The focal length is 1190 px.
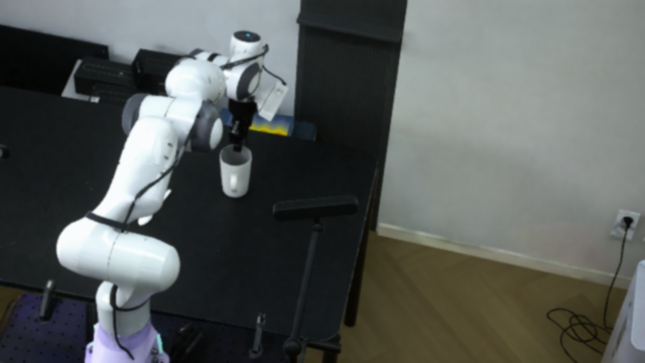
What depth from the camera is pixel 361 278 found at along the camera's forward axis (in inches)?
146.29

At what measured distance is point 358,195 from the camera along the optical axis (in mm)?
3263

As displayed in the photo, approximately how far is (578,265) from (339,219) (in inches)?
48.21

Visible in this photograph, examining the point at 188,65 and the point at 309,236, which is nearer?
the point at 188,65

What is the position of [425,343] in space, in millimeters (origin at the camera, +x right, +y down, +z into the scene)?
(334, 523, 3859)

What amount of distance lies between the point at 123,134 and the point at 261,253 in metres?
0.587

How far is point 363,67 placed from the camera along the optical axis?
369.0 cm

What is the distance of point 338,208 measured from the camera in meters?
2.452

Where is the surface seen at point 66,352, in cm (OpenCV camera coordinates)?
(-58.6, 39.0, 272.7)

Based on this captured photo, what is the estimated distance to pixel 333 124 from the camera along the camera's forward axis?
388.6cm

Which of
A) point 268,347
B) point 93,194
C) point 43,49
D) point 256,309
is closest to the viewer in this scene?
point 268,347

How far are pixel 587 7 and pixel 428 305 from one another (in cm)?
115.8

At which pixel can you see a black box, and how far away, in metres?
(124, 74), 3.753 metres

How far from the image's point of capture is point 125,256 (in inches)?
93.55

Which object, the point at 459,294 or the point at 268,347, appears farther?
the point at 459,294

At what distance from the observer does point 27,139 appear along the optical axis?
131.32 inches

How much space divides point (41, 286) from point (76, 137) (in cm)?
54.2

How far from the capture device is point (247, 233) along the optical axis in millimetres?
3139

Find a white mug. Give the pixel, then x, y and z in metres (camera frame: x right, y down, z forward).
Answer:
(235, 182), at (-0.228, 0.001, 3.129)
